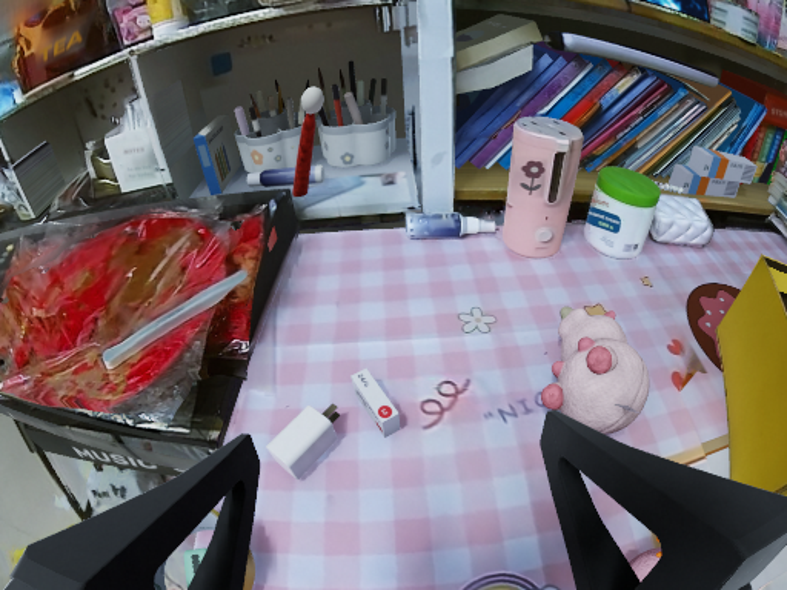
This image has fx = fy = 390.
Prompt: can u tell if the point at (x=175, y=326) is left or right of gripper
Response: left

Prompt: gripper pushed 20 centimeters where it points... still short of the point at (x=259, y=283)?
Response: yep

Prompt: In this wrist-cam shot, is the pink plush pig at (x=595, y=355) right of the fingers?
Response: yep

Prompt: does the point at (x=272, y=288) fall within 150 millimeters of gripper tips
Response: nope

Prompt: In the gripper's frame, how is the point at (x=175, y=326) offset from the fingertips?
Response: left: 20.2 centimeters / down: 7.0 centimeters / forward: 21.3 centimeters

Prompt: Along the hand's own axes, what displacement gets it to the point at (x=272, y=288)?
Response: left: 13.4 centimeters / down: 7.6 centimeters / forward: 32.6 centimeters

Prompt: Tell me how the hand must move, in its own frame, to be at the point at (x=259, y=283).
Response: left: 13.7 centimeters / down: 5.7 centimeters / forward: 29.1 centimeters

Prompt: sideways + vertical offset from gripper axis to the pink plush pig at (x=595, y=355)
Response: right: 14.6 centimeters / down: 5.4 centimeters

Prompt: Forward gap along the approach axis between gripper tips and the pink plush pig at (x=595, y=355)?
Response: around 12.9 centimeters

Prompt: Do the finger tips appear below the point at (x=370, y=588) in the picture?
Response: nope

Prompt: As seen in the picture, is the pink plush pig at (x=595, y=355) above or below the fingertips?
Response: above

